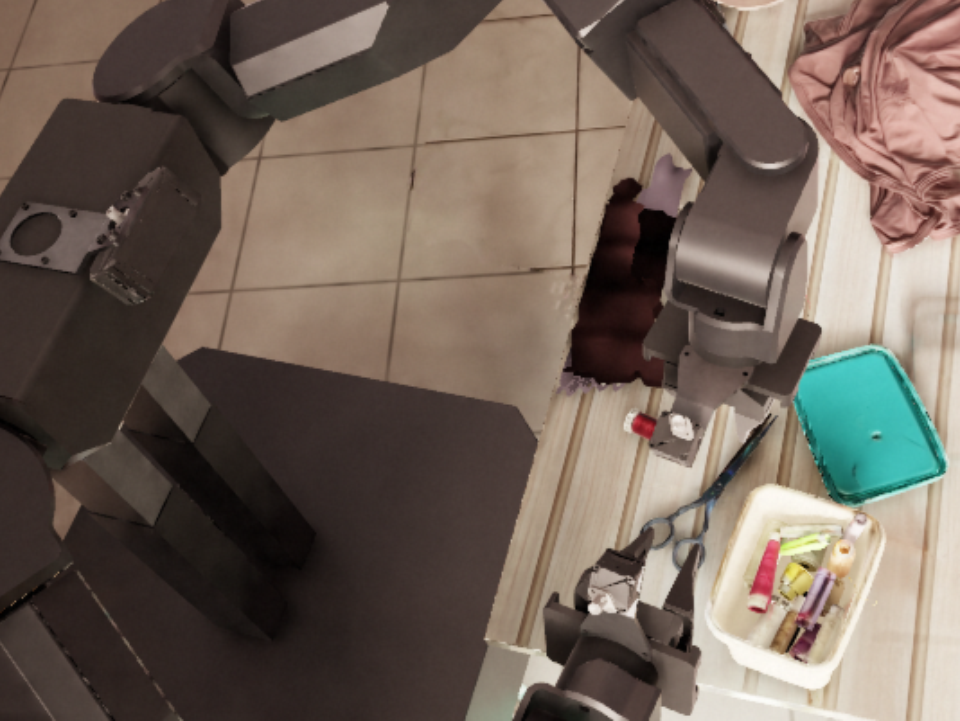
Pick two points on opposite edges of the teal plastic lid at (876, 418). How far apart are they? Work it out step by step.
Real span ≈ 9.6 cm
Edges: (809, 445), (922, 401)
Span in the image = sqrt((922 - 809)^2 + (445 - 401)^2) = 121 px
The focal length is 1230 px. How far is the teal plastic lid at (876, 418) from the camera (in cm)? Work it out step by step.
Depth = focal length * real span / span in the image = 1230 * 9.6 / 121 = 97.6 cm
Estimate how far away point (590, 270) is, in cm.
110.0
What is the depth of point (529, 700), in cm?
74.0
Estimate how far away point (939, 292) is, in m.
1.040
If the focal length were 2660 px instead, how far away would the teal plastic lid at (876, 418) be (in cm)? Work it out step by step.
Depth = focal length * real span / span in the image = 2660 * 9.6 / 121 = 211.0 cm
